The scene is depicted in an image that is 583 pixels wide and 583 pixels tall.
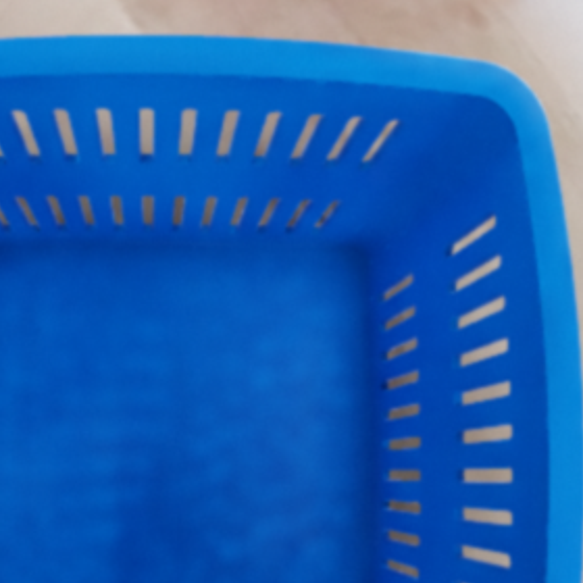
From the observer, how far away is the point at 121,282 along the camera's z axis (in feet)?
0.44

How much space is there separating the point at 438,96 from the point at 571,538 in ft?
0.21

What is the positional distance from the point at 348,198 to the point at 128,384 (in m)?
0.06

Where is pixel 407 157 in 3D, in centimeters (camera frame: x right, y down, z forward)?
(2.0, -2.3, 11.3)

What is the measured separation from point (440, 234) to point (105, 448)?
7.6 centimetres

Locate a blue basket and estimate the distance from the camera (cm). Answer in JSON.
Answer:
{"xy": [184, 446], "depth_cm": 13.0}

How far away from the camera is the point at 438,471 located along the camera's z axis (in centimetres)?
11.3

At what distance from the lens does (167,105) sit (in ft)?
0.31

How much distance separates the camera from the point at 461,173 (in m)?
0.11

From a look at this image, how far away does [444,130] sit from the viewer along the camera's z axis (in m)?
0.11

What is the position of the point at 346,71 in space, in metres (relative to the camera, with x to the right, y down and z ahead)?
(0.009, -0.031, 0.092)

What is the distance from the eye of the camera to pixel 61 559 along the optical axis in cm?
12.0

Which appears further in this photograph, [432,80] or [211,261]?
[211,261]

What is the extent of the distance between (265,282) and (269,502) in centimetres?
4.5

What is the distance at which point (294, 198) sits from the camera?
0.12 meters

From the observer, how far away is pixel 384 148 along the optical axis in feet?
0.36
